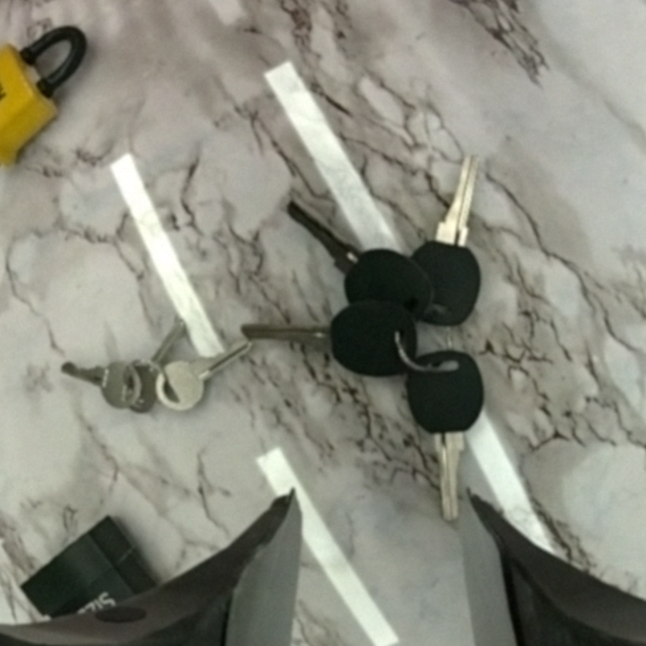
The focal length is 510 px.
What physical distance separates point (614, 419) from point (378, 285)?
10.1cm

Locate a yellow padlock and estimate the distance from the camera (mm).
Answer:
(1, 125), 173 mm

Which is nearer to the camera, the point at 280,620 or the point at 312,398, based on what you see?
the point at 280,620

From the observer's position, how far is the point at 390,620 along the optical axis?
6.81 inches

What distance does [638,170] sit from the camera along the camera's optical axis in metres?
0.164

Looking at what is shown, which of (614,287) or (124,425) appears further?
(124,425)

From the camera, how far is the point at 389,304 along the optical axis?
0.528ft

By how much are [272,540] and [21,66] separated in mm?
212

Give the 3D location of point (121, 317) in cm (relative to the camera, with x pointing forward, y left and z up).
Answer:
(18.9, 7.9, 0.4)

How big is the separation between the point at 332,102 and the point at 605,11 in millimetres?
126

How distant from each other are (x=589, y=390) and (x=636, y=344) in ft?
0.086

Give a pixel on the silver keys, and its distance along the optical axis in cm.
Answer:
[122, 380], 18.4 cm

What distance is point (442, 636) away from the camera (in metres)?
0.170

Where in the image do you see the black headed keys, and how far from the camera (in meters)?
(360, 348), 0.167 meters

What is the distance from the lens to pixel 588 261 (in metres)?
0.167

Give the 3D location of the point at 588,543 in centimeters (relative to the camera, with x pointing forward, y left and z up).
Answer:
(16.4, -10.2, -8.4)

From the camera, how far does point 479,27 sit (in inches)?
6.82

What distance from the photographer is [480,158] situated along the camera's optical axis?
0.566ft

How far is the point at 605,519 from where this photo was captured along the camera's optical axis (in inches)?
6.41

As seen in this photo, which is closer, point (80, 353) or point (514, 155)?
point (514, 155)
